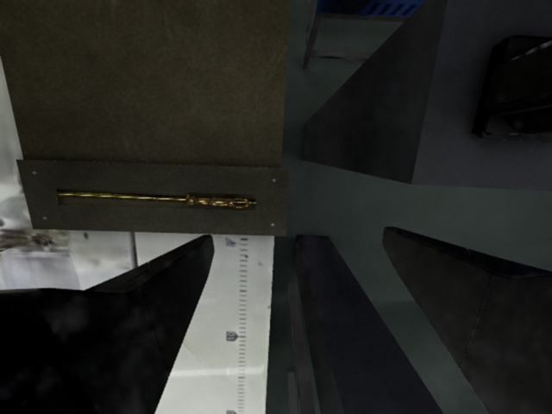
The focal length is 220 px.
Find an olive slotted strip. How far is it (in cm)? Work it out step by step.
Pixel: (47, 211)
Endpoints: (24, 194), (287, 202)
Size in the image = √((287 − 24)² + (202 − 194)²) = 263 px
True size ≈ 20.5 cm
Distance from the camera = focal length × true size / size in the image = 220 × 20.5 / 263 = 17.1 cm
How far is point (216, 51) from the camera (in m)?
0.15
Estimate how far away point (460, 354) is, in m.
0.07
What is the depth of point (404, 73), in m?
0.19
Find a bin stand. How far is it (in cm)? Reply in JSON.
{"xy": [313, 24], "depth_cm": 52.4}
